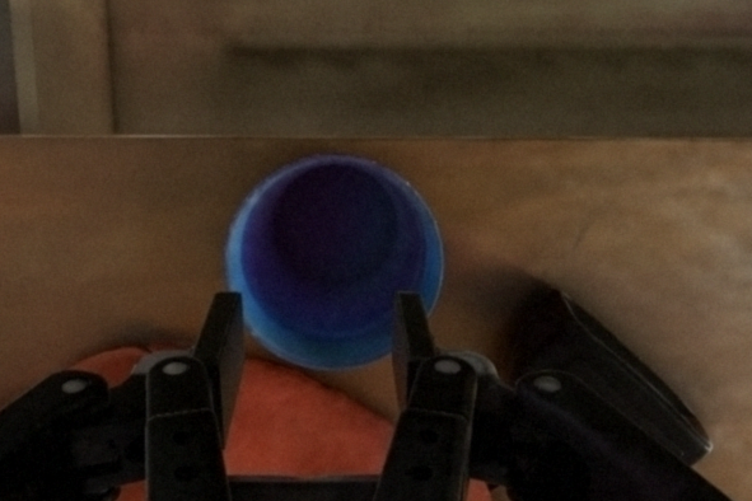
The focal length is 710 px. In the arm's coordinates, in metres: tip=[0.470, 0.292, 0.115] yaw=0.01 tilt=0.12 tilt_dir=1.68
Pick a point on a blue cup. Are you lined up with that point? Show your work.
Blue cup: pixel (334, 298)
Going straight down, the gripper lands at: (329, 221)
Gap right in the picture ≈ 0.003 m
Gap up in the picture ≈ -0.030 m
Picture right, in the arm's axes = (cos(yaw), sin(yaw)) = (cos(0.01), sin(0.01)) = (1.000, 0.010)
Picture up, in the arm's axes = (-sin(yaw), cos(yaw)) = (-0.010, 1.000)
Move = gap right * picture right + gap up * picture up = 0.003 * (1.000, 0.010) + (-0.030) * (-0.010, 1.000) = (0.003, -0.030) m
New position = tip + move = (0.470, 0.292) + (0.003, -0.030) = (0.473, 0.262) m
Distance to move = sqrt(0.003^2 + (-0.030)^2) = 0.030 m
Lined up (within 0.02 m)? 0.030 >= 0.02, so no
